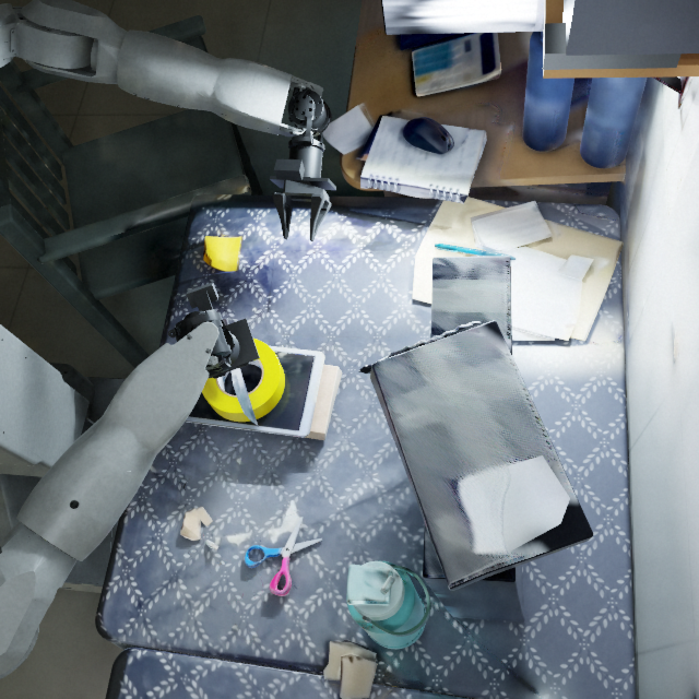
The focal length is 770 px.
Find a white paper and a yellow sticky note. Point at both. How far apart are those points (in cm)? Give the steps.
White paper: at (534, 227), depth ≈ 139.8 cm
Yellow sticky note: at (222, 250), depth ≈ 148.0 cm
Offset across the image ≈ 58.3 cm
Depth offset = 148.0 − 139.8 = 8.2 cm
Total distance = √(offset across the image² + depth offset²) = √(58.3² + 8.2²) = 58.9 cm
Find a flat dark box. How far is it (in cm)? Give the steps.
Position in the image: (466, 397)
Opposite edges: (429, 339), (522, 564)
Span in pixels = √((522 − 429)² + (564 − 339)²) = 243 px
Actual span ≈ 29.4 cm
Depth = focal length × actual span ÷ span in pixels = 770 × 29.4 ÷ 243 = 93.2 cm
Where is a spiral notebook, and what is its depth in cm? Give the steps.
Position in the image: (383, 156)
Opposite edges: (362, 150), (477, 167)
Span in pixels = √((477 − 362)² + (167 − 150)²) = 116 px
Actual span ≈ 22.0 cm
Depth = focal length × actual span ÷ span in pixels = 770 × 22.0 ÷ 116 = 146.0 cm
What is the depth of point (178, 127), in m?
2.00
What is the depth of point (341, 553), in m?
1.22
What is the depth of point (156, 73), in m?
1.24
